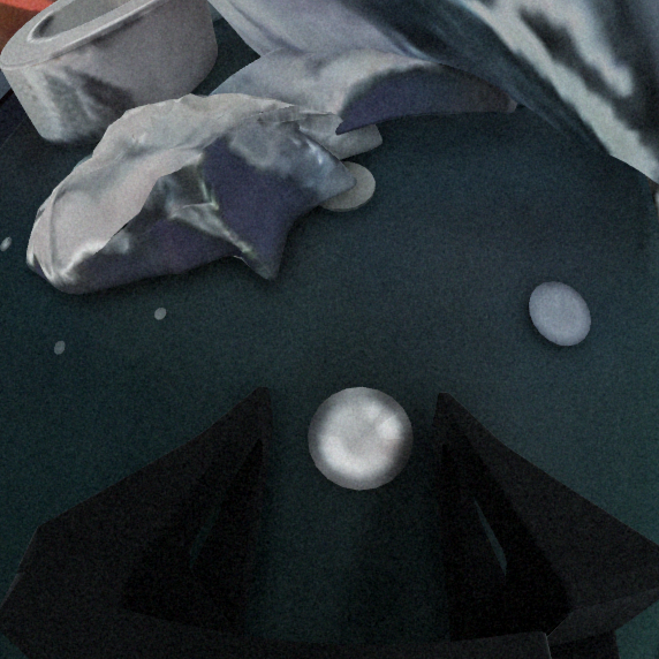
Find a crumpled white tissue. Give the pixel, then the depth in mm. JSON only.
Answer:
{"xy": [98, 224], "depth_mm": 138}

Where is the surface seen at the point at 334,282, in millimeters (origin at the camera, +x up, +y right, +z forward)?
(16, 2, 146)

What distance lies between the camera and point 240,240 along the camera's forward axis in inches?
5.26

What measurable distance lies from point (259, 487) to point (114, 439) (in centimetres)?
6.0

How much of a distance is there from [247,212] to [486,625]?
0.441ft

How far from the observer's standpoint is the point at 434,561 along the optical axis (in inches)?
4.26

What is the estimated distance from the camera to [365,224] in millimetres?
156

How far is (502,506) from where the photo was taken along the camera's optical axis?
0.199 ft

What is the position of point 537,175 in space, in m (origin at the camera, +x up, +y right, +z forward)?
(0.071, 0.095, 0.165)

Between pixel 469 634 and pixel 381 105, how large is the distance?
17.1cm

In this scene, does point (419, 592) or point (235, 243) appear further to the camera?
point (235, 243)

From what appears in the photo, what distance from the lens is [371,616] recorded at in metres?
0.103

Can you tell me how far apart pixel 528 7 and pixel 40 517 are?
0.687 feet

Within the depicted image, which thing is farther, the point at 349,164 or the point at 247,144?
the point at 349,164

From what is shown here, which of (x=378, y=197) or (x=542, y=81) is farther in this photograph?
(x=378, y=197)

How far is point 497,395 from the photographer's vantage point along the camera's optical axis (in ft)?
0.418

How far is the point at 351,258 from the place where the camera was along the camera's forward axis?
0.493ft

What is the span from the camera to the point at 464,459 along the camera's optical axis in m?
0.083
